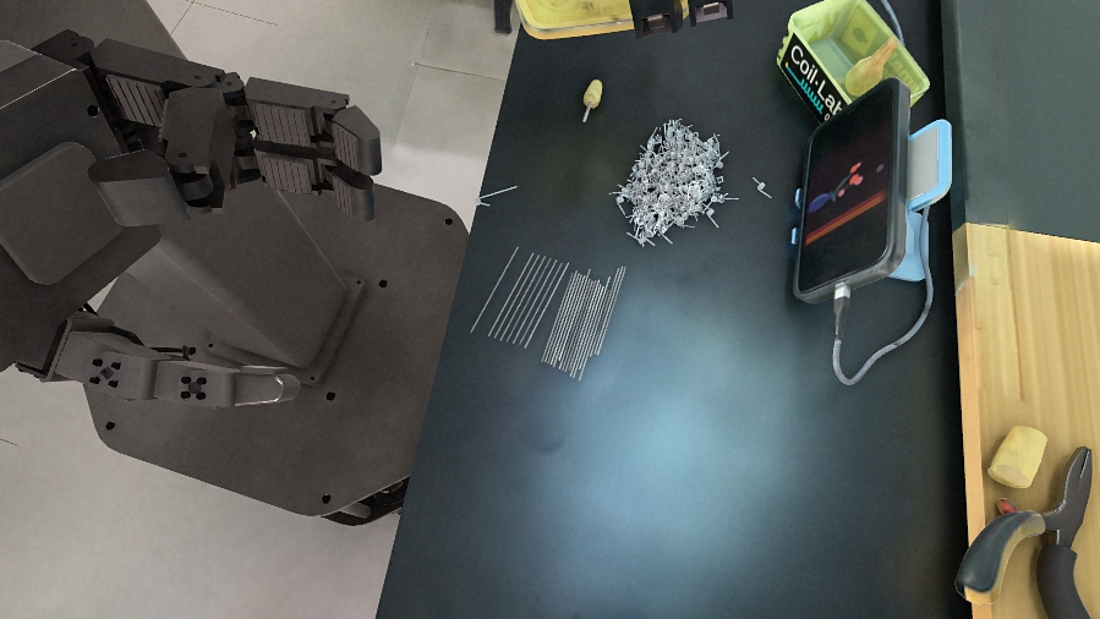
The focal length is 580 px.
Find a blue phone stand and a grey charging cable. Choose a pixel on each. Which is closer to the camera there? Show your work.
Blue phone stand: at (928, 186), depth ≈ 35.0 cm
Grey charging cable: at (921, 247), depth ≈ 42.8 cm
Comparison: 35.0 < 42.8
Closer: blue phone stand
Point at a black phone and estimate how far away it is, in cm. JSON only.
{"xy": [873, 230], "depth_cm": 36.2}
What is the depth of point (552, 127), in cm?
46.4
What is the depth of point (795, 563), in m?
0.365
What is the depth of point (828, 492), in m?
0.379
